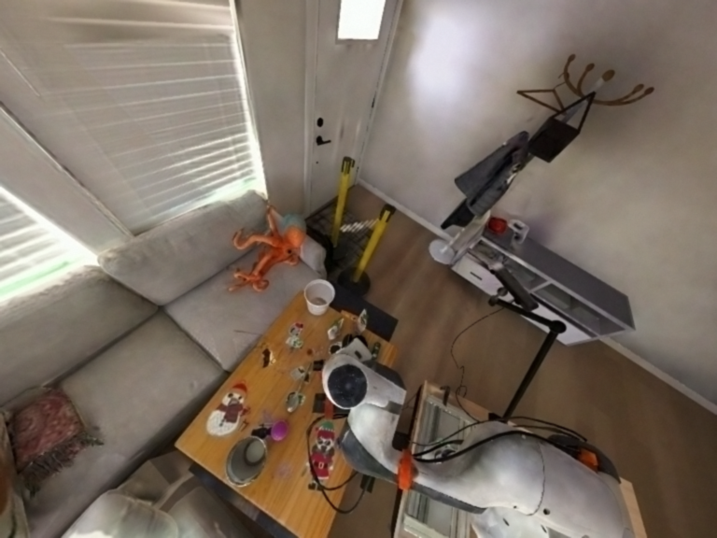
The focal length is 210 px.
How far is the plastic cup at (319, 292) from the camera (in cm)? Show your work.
True size: about 14.0 cm
Opposite edges: (309, 310), (326, 281)
Size in the image = sqrt((326 - 309)^2 + (310 - 281)^2) = 34 px
Distance from the camera = focal length * true size / size in the image = 210 * 14.0 / 34 = 86.5 cm
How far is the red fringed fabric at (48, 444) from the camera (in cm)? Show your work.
True size: about 38.7 cm
Opposite edges: (13, 398), (67, 469)
Size in the image = sqrt((67 - 13)^2 + (469 - 398)^2) = 89 px
Distance from the camera = focal length * true size / size in the image = 210 * 38.7 / 89 = 91.3 cm
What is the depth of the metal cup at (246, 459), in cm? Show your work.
True size: about 13.9 cm
Opposite edges: (234, 484), (258, 437)
Size in the image = sqrt((258 - 234)^2 + (484 - 437)^2) = 53 px
Distance from the camera = focal length * true size / size in the image = 210 * 13.9 / 53 = 55.1 cm
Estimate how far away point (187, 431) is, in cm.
62.1
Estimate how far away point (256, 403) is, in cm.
69.3
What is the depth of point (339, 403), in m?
0.358
